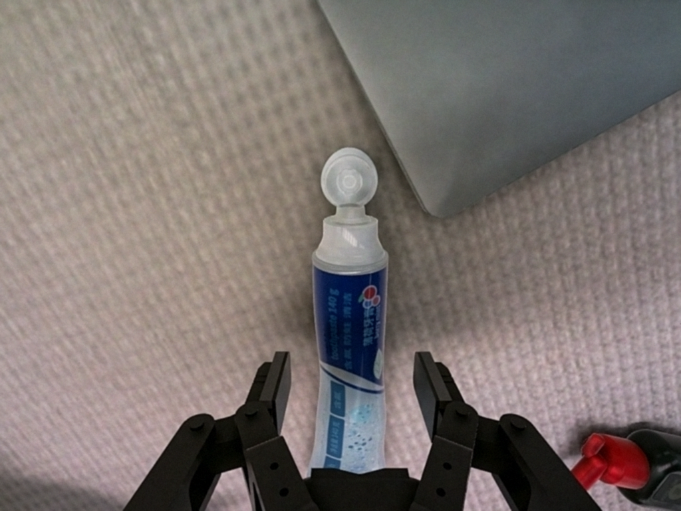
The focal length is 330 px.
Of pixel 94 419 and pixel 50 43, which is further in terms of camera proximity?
pixel 94 419

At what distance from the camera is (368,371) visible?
0.560ft

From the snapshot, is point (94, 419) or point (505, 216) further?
point (94, 419)

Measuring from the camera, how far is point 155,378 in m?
0.215

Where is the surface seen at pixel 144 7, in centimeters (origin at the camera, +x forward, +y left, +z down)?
(15.3, 9.0, -11.4)

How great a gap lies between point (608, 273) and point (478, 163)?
0.358 feet

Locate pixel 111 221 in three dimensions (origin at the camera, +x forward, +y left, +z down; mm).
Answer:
(183, 126, -19)

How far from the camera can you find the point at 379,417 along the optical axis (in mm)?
189

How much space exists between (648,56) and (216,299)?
0.244 meters

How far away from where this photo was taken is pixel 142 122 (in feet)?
0.551

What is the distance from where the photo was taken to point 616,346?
0.208 metres

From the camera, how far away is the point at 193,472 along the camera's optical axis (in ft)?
0.350

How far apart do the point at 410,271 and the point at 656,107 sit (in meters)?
0.145

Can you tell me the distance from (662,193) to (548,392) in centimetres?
13.5

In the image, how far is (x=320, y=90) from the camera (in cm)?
16.4

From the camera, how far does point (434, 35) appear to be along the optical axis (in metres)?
0.144
